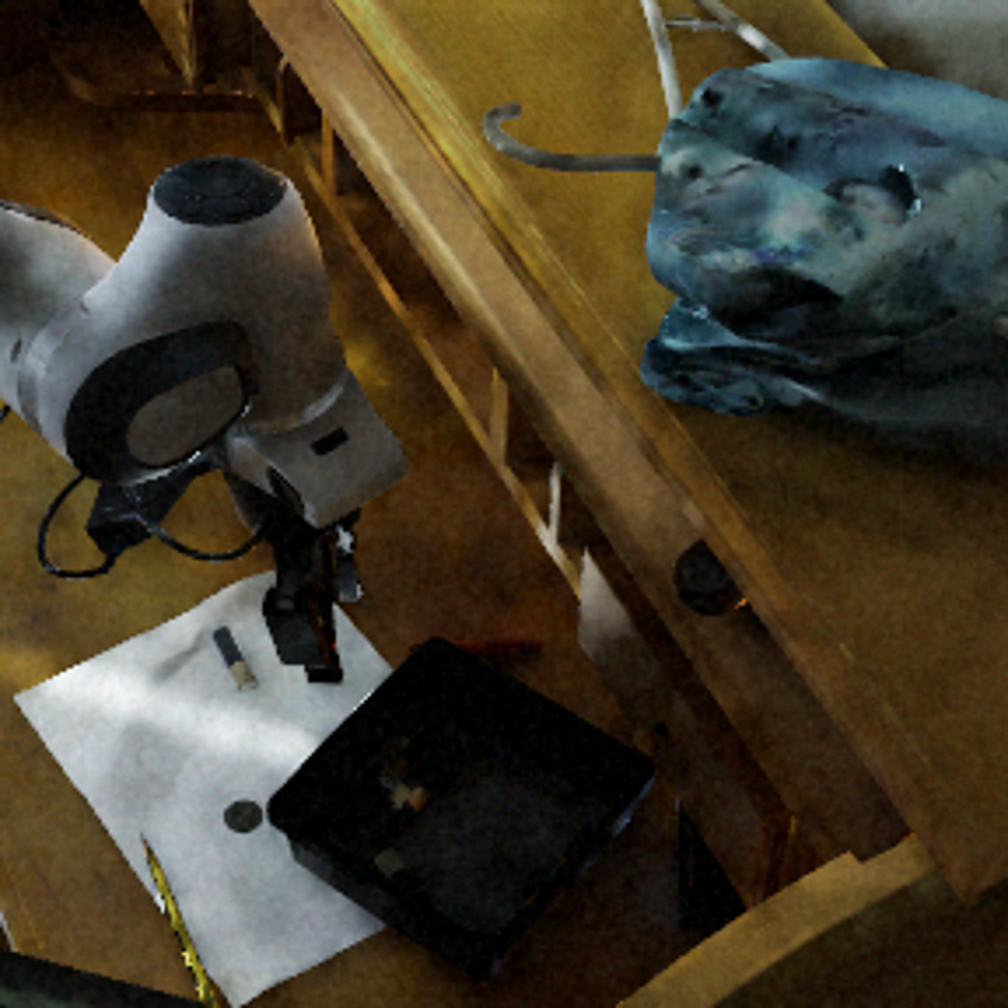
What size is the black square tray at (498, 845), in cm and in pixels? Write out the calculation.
True span ≈ 17.7 cm
Edge pixels: (343, 720), (577, 884)
Apparent span = √((577 - 343)² + (884 - 720)²) = 286 px
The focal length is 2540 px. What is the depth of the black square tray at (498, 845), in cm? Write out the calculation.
Distance = focal length × true span / apparent span = 2540 × 17.7 / 286 = 157.2 cm
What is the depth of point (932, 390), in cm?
114.6
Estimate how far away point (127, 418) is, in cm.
127.9
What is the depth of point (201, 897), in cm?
152.8
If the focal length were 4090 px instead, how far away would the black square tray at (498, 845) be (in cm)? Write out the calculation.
Distance = focal length × true span / apparent span = 4090 × 17.7 / 286 = 253.1 cm
